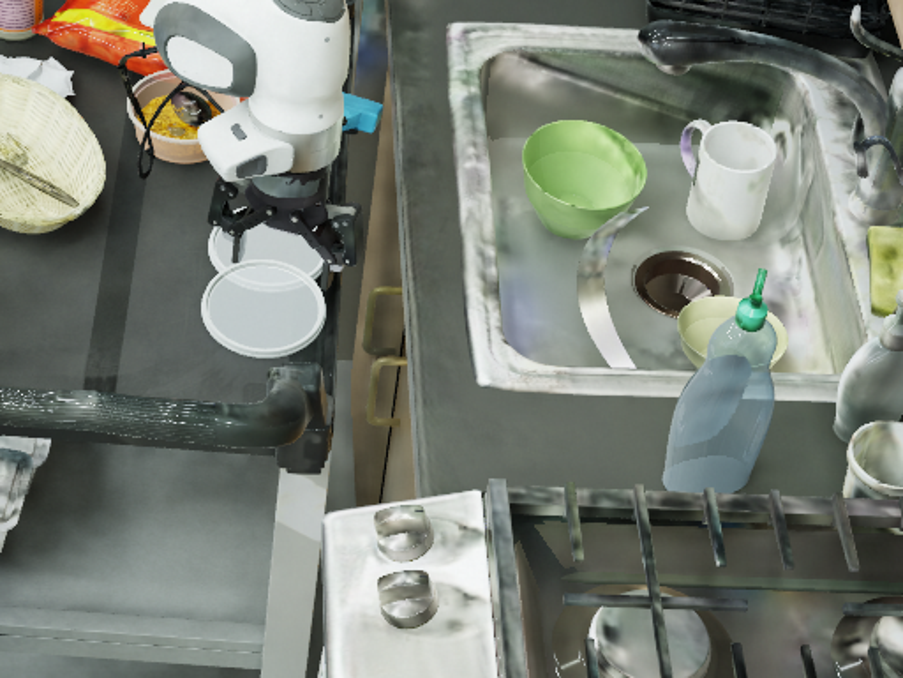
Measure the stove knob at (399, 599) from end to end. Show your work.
Actual span ≈ 5.0 cm
Edge pixels: (377, 599), (439, 599)
Span in the image = 439 - 377 = 62 px
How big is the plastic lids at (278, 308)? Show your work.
Actual span ≈ 12.1 cm
Edge pixels: (201, 308), (326, 308)
Span in the image = 326 - 201 = 125 px
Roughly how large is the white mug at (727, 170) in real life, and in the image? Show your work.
Actual span ≈ 13.0 cm
Edge pixels: (724, 241), (730, 122)
Span in the image = √((730 - 724)² + (241 - 122)²) = 119 px
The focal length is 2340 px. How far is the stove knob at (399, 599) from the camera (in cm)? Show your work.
Depth = focal length × actual span / span in the image = 2340 × 5.0 / 62 = 188.7 cm
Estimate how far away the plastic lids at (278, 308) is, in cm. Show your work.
Depth = focal length × actual span / span in the image = 2340 × 12.1 / 125 = 226.5 cm
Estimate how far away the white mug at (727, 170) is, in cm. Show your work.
Depth = focal length × actual span / span in the image = 2340 × 13.0 / 119 = 255.6 cm
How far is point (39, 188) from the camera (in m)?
2.32
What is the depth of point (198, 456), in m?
2.58
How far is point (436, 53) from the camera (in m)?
2.53
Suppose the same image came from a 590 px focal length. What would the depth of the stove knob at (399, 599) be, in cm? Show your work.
Depth = focal length × actual span / span in the image = 590 × 5.0 / 62 = 47.6 cm
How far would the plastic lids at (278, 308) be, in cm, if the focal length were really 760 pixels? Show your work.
Depth = focal length × actual span / span in the image = 760 × 12.1 / 125 = 73.6 cm
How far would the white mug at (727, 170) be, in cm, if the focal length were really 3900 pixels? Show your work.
Depth = focal length × actual span / span in the image = 3900 × 13.0 / 119 = 426.1 cm
